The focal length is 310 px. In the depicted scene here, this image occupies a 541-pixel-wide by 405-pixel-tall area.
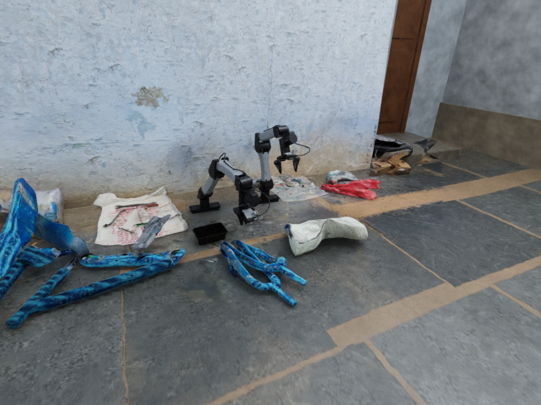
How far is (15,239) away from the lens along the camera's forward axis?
1.423 meters

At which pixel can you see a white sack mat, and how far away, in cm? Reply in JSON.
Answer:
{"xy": [110, 210], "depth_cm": 203.1}

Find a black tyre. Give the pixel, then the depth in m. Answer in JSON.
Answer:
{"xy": [389, 149], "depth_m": 2.978}

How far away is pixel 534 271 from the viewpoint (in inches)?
63.42

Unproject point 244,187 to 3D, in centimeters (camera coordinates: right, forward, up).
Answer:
(-13.5, 162.5, 7.8)

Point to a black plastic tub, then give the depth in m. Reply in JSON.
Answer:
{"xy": [216, 231], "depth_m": 1.804}

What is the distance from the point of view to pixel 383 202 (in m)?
2.277

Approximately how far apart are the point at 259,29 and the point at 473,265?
191.3cm

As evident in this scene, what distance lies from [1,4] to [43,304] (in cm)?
144.8

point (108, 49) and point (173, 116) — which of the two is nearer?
point (108, 49)

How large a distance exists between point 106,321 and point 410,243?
1549 mm

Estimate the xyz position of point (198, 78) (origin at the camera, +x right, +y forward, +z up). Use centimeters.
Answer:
(-46.6, 204.3, 81.0)

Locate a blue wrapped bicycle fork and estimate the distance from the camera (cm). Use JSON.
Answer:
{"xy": [276, 266], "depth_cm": 144.8}

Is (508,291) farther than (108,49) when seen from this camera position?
No

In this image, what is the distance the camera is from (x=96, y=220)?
1.934 m

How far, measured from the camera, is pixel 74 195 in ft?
6.525

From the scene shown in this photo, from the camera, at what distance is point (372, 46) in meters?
2.509

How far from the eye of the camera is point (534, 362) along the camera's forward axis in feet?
3.618

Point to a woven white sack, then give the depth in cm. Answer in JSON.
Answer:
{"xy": [306, 235], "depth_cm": 163.0}

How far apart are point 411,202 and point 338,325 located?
1407 millimetres

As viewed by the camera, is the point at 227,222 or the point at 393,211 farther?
the point at 393,211

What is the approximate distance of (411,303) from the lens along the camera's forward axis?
134.4 centimetres
